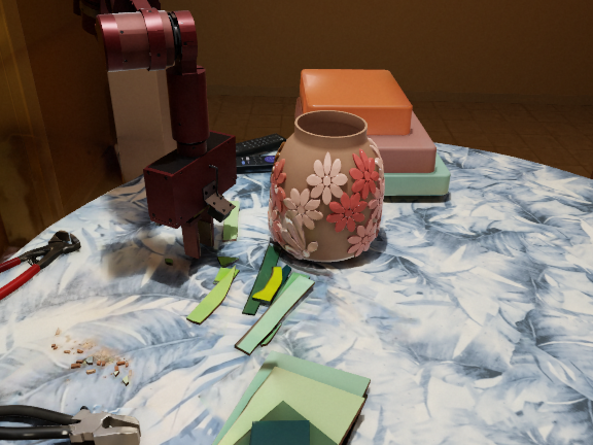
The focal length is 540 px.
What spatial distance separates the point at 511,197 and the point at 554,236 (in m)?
0.13

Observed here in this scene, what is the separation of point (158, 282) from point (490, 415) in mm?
435

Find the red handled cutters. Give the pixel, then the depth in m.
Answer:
(56, 242), 0.781 m

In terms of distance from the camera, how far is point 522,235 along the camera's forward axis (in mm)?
857

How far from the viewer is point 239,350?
628 mm

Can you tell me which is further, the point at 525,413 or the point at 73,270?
the point at 73,270

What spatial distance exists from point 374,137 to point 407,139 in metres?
0.06

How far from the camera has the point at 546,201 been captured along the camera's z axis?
3.126ft

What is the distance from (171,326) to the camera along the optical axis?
2.159 feet

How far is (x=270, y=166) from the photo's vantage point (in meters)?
1.00

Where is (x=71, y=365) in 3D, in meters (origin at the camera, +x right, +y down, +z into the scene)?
(-0.248, 0.157, 0.595)

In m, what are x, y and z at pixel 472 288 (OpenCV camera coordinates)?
(0.236, 0.089, 0.739)

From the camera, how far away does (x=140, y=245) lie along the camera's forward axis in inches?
31.50

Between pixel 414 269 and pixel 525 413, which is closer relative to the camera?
pixel 525 413

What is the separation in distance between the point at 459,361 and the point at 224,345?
27.0cm

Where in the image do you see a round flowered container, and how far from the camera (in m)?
(319, 157), 0.703 m

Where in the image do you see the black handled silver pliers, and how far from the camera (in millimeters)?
(123, 426), 511 millimeters

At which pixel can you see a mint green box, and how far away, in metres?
(415, 184), 0.915 metres

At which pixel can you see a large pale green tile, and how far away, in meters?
(288, 386), 0.557 meters

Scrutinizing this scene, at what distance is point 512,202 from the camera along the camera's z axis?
37.25 inches

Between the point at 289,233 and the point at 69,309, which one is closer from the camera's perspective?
the point at 69,309

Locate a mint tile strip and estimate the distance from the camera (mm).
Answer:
(282, 304), 686 mm

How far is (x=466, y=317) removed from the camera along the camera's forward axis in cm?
68.9
